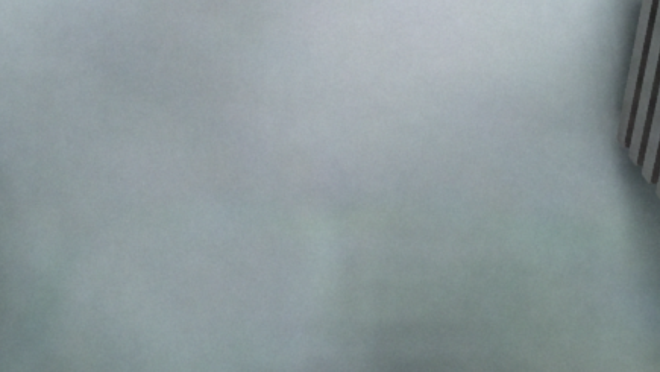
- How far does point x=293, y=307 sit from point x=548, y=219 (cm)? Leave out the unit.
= 3.2
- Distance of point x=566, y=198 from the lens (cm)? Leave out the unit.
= 10.4
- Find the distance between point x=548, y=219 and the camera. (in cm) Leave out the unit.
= 10.4
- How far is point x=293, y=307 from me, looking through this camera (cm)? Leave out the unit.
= 10.5
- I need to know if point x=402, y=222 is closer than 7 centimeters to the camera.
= No.
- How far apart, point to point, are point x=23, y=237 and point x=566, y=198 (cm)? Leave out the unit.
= 6.5
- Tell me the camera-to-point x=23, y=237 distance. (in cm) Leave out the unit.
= 10.2
